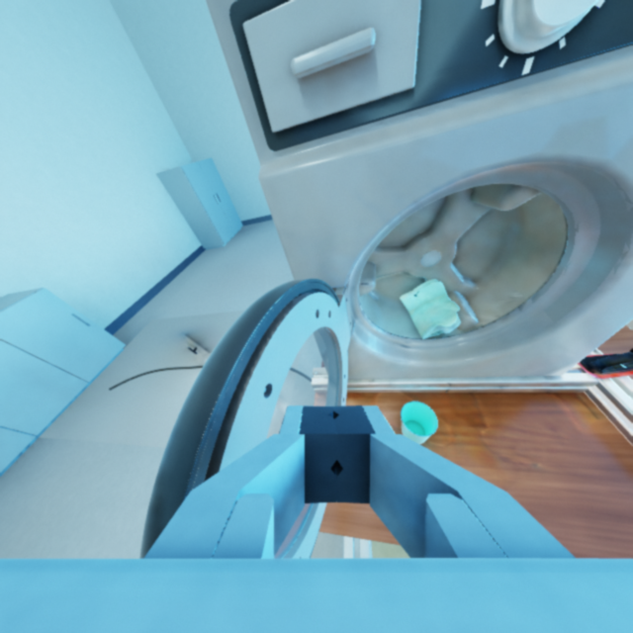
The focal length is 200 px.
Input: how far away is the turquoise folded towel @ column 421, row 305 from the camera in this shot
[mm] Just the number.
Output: 366
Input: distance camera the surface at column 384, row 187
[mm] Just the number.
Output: 160
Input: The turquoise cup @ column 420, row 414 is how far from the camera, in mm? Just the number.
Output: 324
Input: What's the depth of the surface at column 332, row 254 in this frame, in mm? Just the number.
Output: 206
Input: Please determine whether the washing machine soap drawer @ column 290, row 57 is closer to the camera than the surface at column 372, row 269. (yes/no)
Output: Yes
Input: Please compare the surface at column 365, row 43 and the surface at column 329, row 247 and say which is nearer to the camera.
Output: surface at column 365, row 43
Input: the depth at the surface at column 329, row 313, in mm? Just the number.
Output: 189
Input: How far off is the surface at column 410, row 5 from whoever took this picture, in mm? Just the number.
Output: 109
